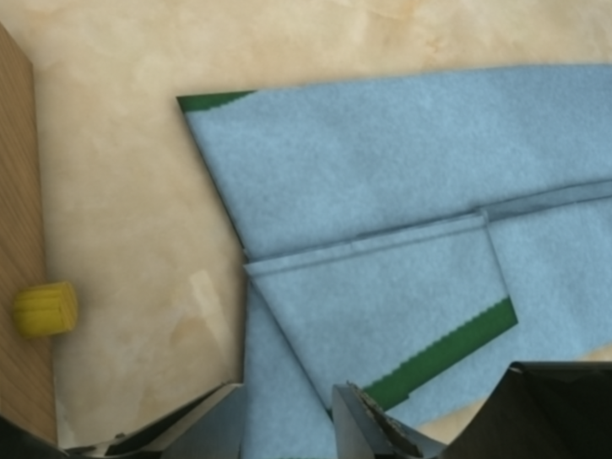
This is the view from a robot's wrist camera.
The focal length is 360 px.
what is distance of the spot at [460, 200] to the camera
[A] 5.0 cm [B] 10.0 cm [C] 20.0 cm
Answer: C
Depth of the spot at [536, 283] from the viewer?
[A] 38.8 cm [B] 20.1 cm
Answer: B
What's the camera's distance to the spot at [24, 62]?
[A] 10.3 cm [B] 15.3 cm
Answer: B
